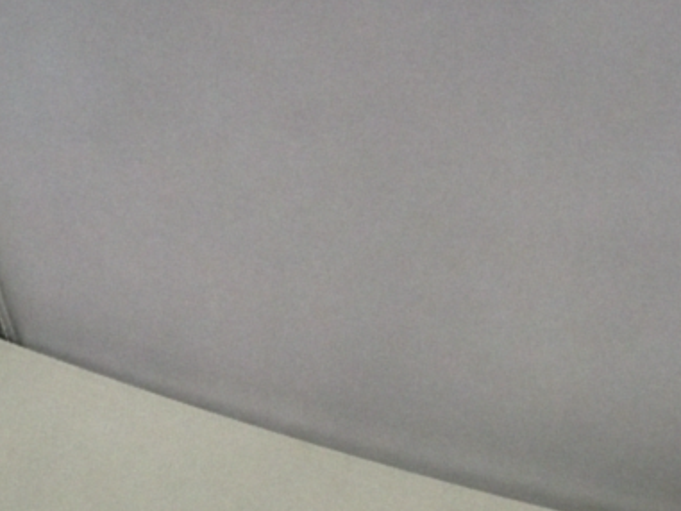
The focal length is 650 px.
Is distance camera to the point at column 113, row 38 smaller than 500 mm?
Yes.
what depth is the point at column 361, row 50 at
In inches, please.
11.8 in.
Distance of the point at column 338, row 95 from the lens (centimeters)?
31.5 cm.
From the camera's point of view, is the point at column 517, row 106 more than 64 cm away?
No.
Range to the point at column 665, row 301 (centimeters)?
26.4 cm.
